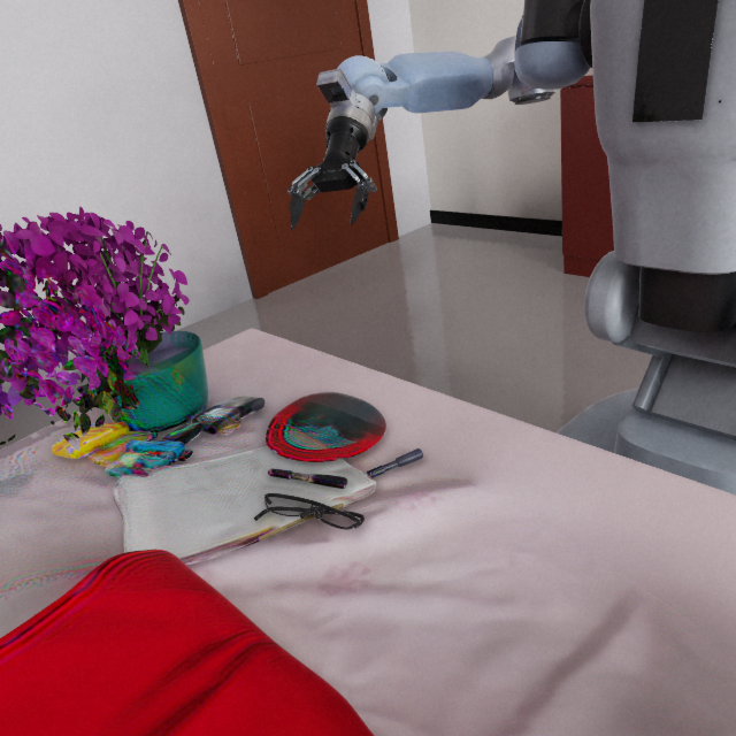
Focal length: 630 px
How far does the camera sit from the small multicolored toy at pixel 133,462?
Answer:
887 mm
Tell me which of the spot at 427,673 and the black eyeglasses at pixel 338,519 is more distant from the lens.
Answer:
the black eyeglasses at pixel 338,519
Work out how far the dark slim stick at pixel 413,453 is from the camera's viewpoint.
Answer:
798 mm
